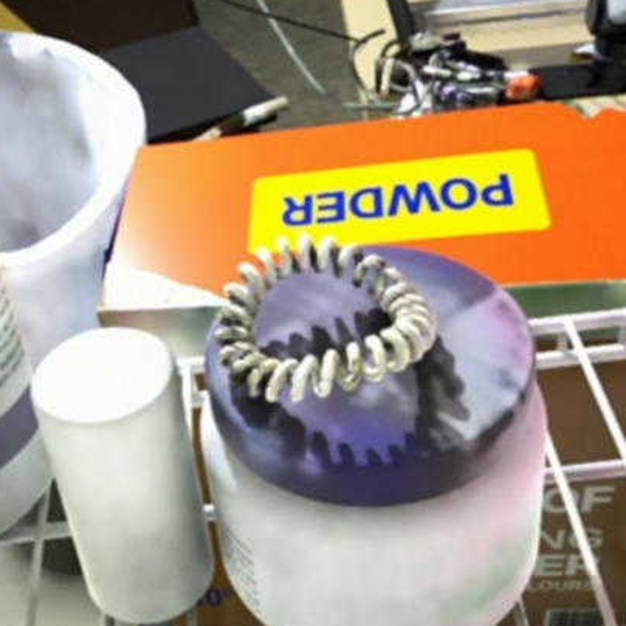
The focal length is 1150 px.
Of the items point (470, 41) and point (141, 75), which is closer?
point (470, 41)

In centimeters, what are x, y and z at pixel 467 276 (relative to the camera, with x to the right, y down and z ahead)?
(4.7, -1.1, 36.0)

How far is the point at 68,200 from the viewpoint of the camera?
81.4cm

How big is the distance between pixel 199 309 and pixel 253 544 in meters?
0.202

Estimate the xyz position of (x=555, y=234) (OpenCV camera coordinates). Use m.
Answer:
(0.115, -0.037, 0.554)

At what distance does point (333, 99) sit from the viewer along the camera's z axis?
132.5 centimetres

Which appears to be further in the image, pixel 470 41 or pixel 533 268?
pixel 470 41

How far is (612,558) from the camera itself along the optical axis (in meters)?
0.650

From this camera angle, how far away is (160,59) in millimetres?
1791

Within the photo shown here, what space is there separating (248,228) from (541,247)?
0.141 m

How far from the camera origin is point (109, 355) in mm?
332

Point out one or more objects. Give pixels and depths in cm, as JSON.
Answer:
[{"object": "small white canister", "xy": [118, 481], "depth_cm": 32.6}, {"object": "coil hair tie", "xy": [398, 341], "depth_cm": 30.8}]

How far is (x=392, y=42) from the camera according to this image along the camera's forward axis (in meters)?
1.469

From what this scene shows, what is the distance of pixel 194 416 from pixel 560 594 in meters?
0.243

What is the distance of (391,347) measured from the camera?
0.317m

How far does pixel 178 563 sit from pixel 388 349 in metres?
0.100

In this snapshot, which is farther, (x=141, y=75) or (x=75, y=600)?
(x=141, y=75)

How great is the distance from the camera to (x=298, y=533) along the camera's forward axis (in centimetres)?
32.4
